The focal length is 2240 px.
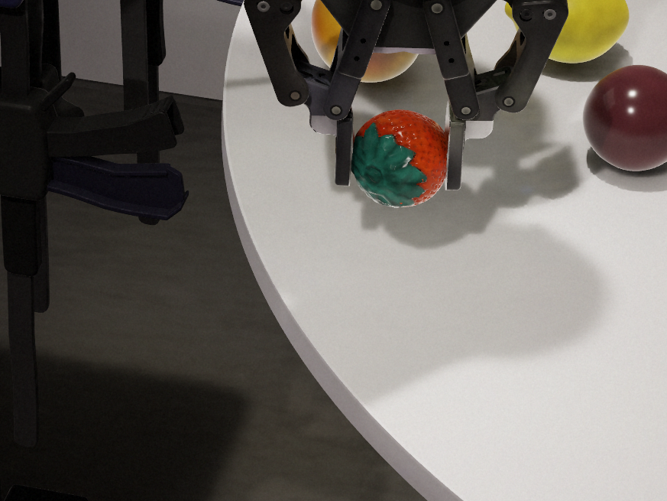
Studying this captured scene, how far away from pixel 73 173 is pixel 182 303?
102.3cm

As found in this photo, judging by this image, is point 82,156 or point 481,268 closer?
point 481,268

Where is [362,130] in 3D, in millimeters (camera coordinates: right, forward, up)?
(13, 1006, 54)

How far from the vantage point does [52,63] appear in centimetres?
142.1

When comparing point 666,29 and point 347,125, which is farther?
point 666,29

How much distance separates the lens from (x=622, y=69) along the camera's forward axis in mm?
1102

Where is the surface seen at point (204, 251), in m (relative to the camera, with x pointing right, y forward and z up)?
(-0.133, 2.300, -0.001)

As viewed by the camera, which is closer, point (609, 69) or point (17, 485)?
point (609, 69)

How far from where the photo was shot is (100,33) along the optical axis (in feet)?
8.17

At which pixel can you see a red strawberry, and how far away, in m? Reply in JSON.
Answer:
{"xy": [416, 151], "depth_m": 0.991}

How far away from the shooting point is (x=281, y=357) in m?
2.17

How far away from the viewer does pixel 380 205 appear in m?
1.09

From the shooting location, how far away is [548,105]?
116.6cm

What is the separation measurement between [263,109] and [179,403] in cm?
98.3

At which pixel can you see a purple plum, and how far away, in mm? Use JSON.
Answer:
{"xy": [623, 132], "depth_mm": 1087}

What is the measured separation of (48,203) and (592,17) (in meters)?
1.27

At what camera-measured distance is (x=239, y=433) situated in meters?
2.08

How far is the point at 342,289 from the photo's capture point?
1.03 metres

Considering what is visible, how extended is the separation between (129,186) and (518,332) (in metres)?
0.28
